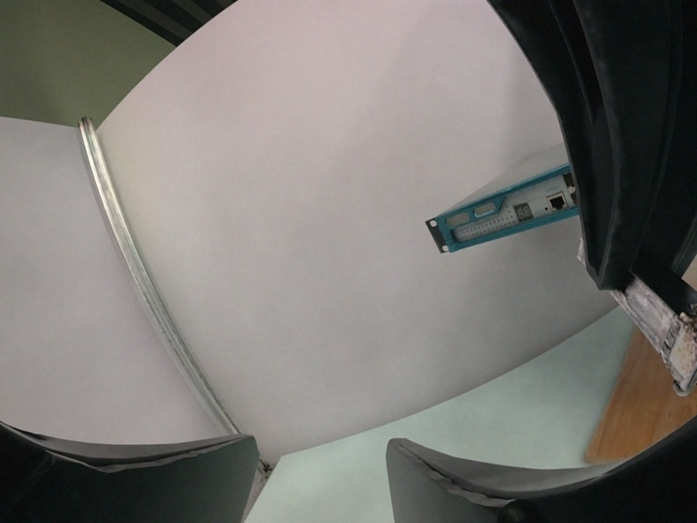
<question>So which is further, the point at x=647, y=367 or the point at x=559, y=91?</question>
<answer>The point at x=647, y=367, I'd say.</answer>
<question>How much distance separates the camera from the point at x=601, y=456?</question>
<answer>Maybe 240 millimeters.</answer>
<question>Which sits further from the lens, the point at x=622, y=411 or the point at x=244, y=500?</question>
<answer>The point at x=622, y=411 sits farther back.</answer>
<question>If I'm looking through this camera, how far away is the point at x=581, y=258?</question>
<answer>Close to 76 millimeters.</answer>
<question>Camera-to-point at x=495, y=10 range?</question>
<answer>70 millimeters.</answer>
